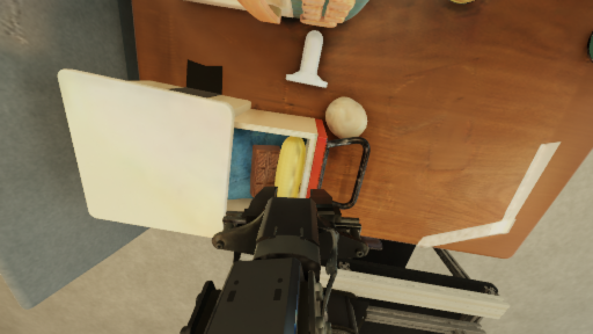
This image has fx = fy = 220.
How much farther off is the white potato at [348, 116] than the drawer cabinet at [165, 160]?
(A) 1.8 cm
(B) 4.2 cm
(C) 2.8 cm
-> B
How much farther off is point [436, 313] than point [190, 14]?
(A) 21.2 cm
(B) 13.5 cm
(C) 5.4 cm
(D) 8.5 cm
-> A
How much farther off is point [536, 260] than point [557, 100]?
(A) 410.9 cm
(B) 92.0 cm
(C) 151.6 cm
(D) 249.6 cm
-> B
How much farther off is point [549, 95] than point [309, 213]?
(A) 7.1 cm
(B) 14.6 cm
-> B
